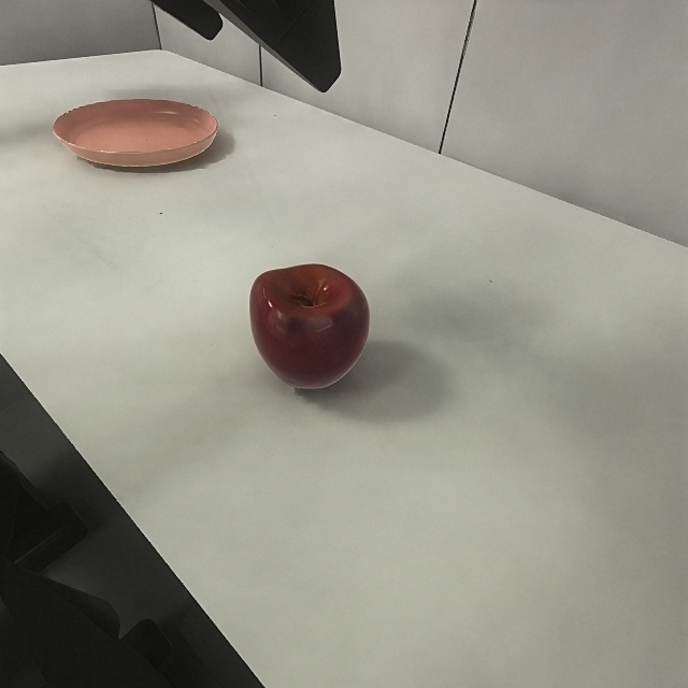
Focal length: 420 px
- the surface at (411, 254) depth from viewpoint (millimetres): 435
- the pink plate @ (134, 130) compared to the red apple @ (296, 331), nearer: red apple
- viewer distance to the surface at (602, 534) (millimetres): 242
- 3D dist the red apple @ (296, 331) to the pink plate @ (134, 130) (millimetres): 536
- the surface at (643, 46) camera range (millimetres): 444
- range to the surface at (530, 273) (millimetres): 428
